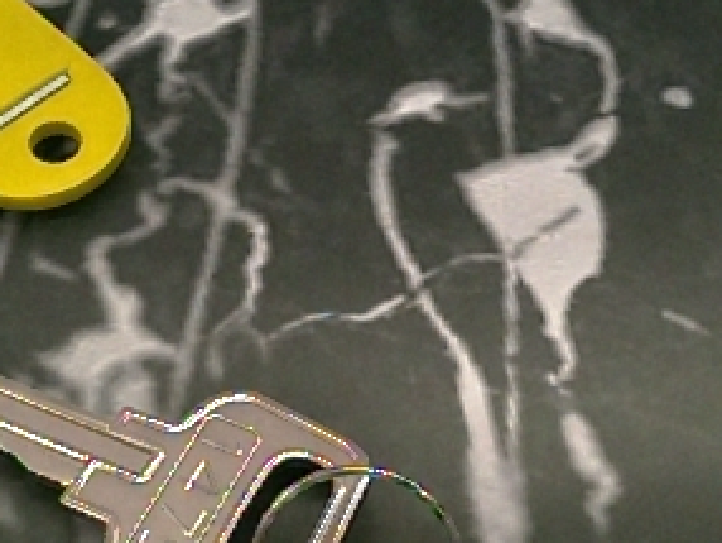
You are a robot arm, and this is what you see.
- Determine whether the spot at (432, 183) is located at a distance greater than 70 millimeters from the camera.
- Yep.
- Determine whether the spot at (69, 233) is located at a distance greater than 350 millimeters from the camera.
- Nope.
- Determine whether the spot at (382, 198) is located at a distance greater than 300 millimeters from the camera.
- Nope.
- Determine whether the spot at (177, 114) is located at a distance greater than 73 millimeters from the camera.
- Yep.
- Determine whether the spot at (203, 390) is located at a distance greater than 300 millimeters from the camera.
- Nope.
